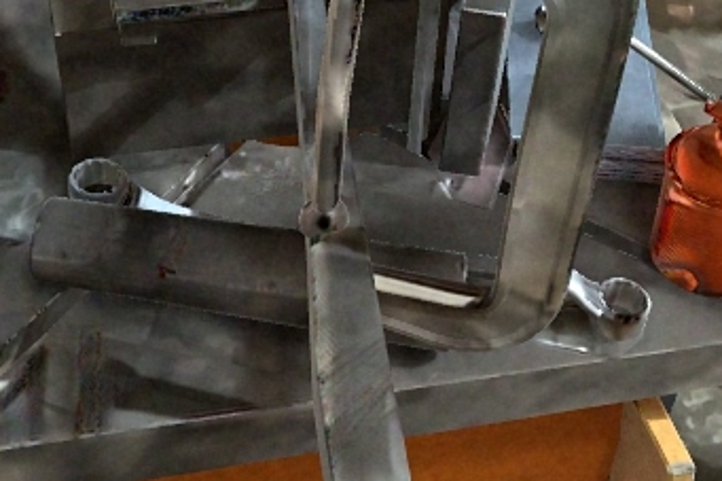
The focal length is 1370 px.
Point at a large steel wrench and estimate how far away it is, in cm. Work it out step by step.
Pixel: (634, 301)
Opposite edges: (578, 303), (647, 313)
Span in the image = sqrt((647 - 578)^2 + (313 - 303)^2) = 70 px
True span ≈ 3.9 cm
Depth = focal length * true span / span in the image = 1370 * 3.9 / 70 = 76.3 cm
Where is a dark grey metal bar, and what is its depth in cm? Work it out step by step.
Pixel: (174, 261)
Opposite edges: (166, 302), (181, 214)
Span in the image = sqrt((181 - 166)^2 + (302 - 214)^2) = 89 px
True span ≈ 4.9 cm
Depth = focal length * true span / span in the image = 1370 * 4.9 / 89 = 75.4 cm
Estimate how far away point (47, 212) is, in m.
0.751
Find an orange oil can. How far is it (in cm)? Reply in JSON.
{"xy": [695, 217], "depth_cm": 76.5}
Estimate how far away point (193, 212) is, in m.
0.811
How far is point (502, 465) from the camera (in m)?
0.899
